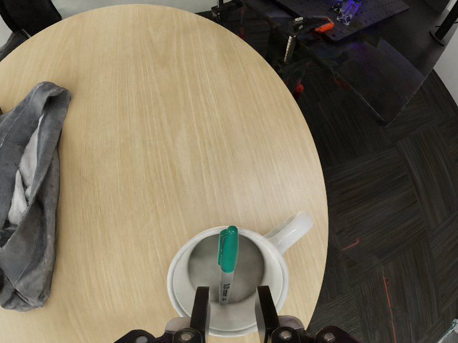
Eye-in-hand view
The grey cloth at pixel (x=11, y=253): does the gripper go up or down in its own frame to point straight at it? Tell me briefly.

Shift down.

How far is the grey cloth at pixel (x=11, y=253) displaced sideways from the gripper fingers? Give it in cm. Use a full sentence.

In the left-right direction, the grey cloth at pixel (x=11, y=253) is displaced from the claw by 26.7cm to the left.

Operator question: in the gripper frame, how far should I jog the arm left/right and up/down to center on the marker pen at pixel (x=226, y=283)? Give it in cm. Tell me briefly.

Move 0.4cm to the left and 3.3cm down.

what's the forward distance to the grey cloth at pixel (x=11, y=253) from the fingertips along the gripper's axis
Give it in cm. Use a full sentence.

Depth-wise, along the approach, the grey cloth at pixel (x=11, y=253) lies in front of the fingers by 5.0cm.

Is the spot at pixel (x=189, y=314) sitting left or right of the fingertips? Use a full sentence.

The lateral correction needed for the spot at pixel (x=189, y=314) is to the left.

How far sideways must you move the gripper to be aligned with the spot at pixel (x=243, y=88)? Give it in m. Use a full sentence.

The lateral move that lines the hand up with the spot at pixel (x=243, y=88) is 0.023m to the right.

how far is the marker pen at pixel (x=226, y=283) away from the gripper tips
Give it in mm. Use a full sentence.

The marker pen at pixel (x=226, y=283) sits 68mm from the gripper's fingertips.

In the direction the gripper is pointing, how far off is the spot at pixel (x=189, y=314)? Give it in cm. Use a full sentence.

Depth-wise, along the approach, the spot at pixel (x=189, y=314) lies in front of the fingers by 2.1cm.

